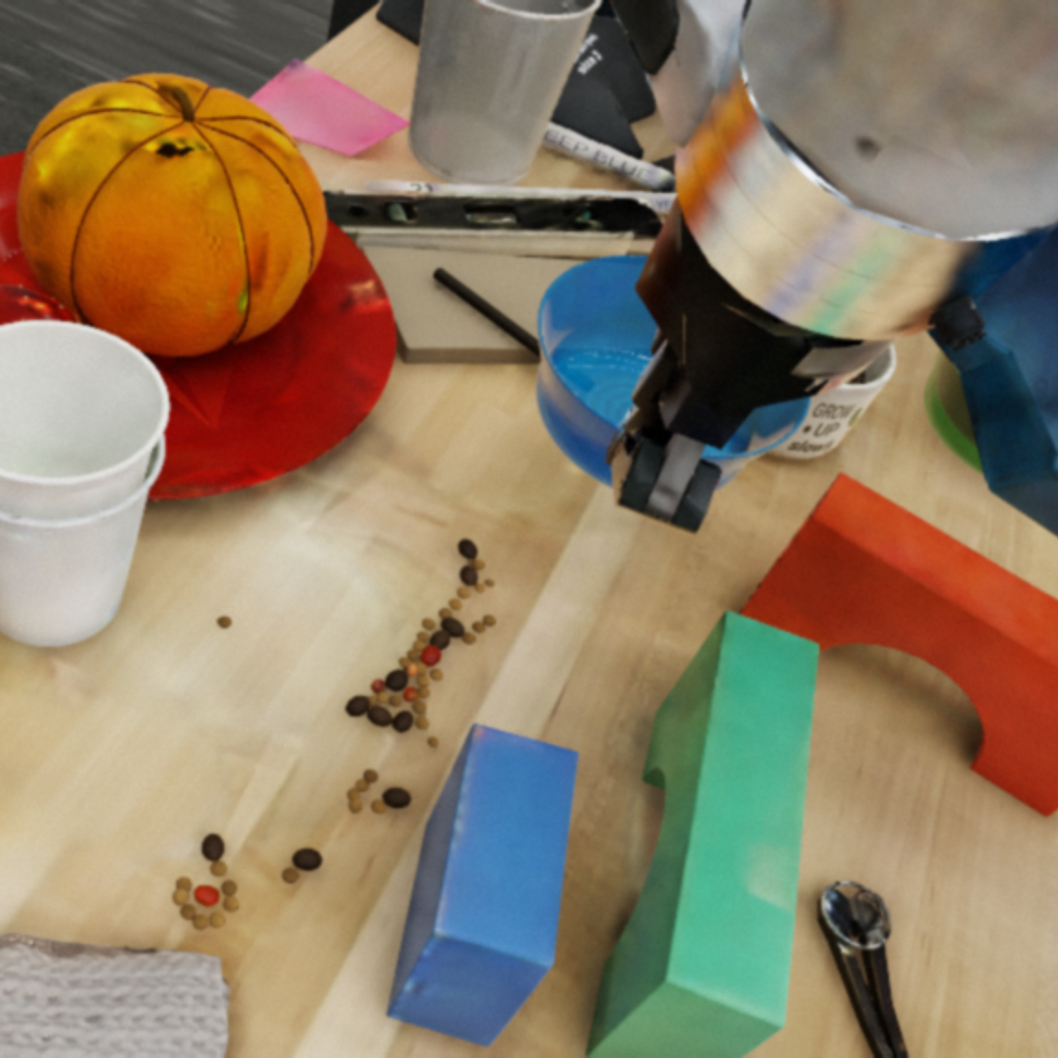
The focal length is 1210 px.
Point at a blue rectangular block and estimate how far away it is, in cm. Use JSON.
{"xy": [487, 928], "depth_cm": 35.5}
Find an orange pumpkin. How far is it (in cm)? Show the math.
Location: (221, 245)
Opposite edges: (29, 140), (305, 282)
Apparent size = √((305 - 29)² + (282 - 140)²) = 310 px
True size ≈ 13.6 cm
Depth = focal length × true size / apparent size = 1210 × 13.6 / 310 = 53.1 cm
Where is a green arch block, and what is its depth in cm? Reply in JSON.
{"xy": [695, 972], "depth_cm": 35.8}
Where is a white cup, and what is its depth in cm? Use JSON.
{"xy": [4, 399], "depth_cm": 44.6}
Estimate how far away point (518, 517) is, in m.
0.569
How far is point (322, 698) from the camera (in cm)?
48.4
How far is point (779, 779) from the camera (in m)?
0.408
